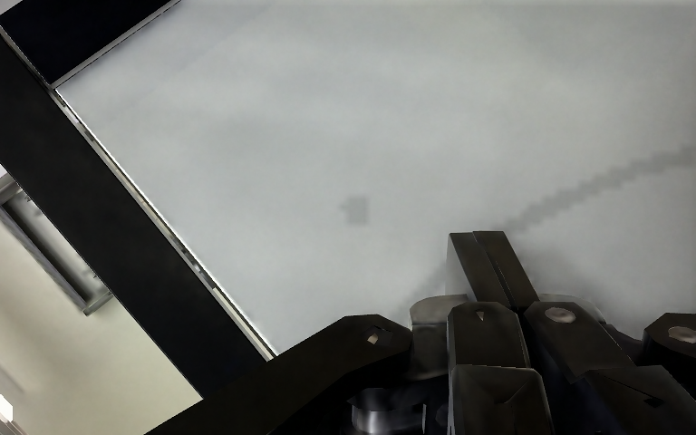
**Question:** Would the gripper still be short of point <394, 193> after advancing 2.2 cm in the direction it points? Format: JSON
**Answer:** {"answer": true}

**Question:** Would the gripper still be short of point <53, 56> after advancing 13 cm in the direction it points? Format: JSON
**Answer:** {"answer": true}

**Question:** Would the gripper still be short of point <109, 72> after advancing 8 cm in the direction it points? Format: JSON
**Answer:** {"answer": true}

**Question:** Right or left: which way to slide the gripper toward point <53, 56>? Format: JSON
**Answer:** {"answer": "left"}

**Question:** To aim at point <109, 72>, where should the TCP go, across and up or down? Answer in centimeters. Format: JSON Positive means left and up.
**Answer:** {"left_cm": 13.3, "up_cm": 1.0}

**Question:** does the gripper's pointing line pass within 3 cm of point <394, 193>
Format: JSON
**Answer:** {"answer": true}

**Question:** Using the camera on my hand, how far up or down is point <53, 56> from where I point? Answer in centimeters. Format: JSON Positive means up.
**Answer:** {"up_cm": 1.6}

